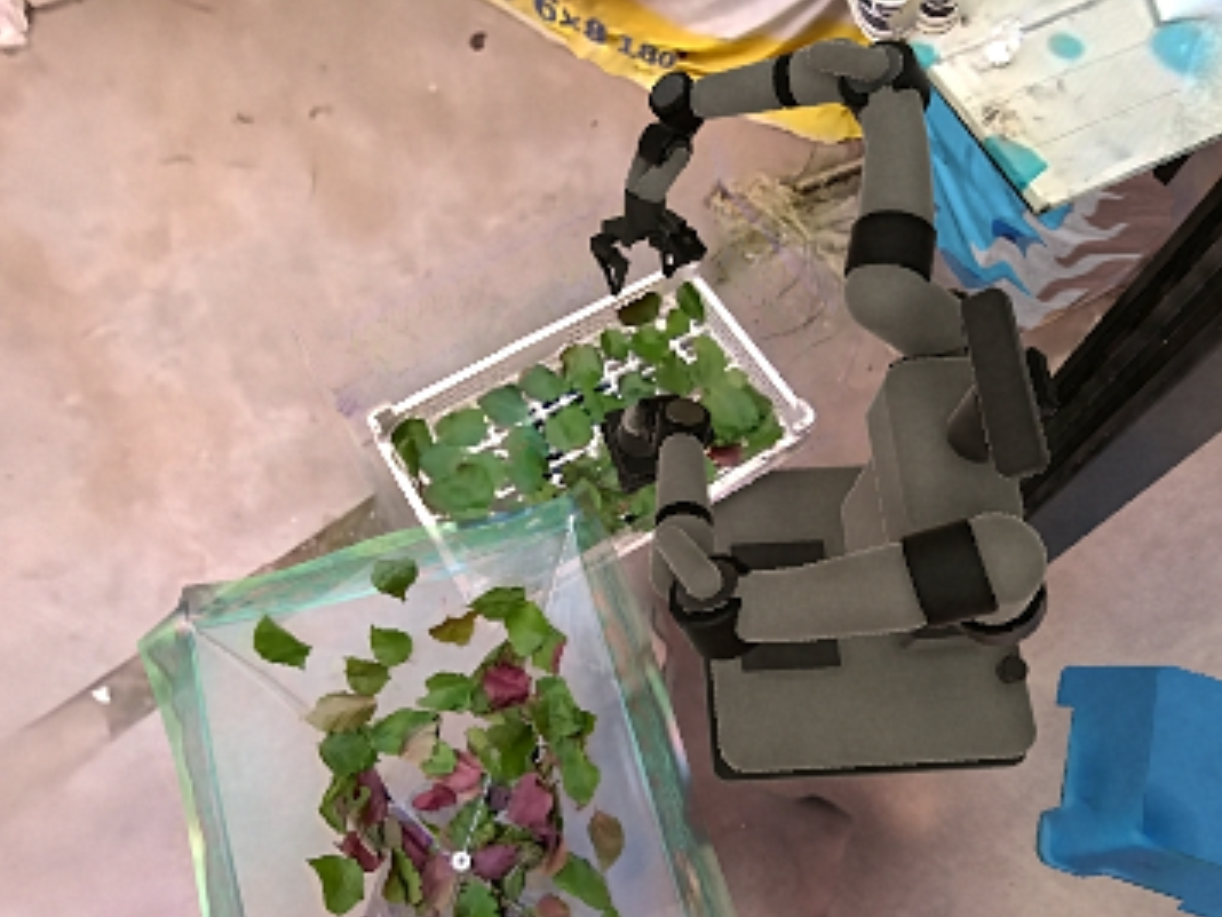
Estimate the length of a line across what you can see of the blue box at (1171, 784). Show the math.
Physical span: about 34.3 cm
Edges: (1156, 892), (1189, 669)
Apparent span = sqrt((1189 - 1156)^2 + (892 - 669)^2) = 225 px
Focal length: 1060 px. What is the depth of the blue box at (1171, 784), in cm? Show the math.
Distance from the camera = focal length * physical span / apparent span = 1060 * 34.3 / 225 = 161.6 cm
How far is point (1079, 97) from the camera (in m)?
1.585
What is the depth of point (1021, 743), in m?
1.554
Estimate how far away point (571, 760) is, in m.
1.346
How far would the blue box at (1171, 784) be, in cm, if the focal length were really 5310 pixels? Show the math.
Distance from the camera = focal length * physical span / apparent span = 5310 * 34.3 / 225 = 809.5 cm
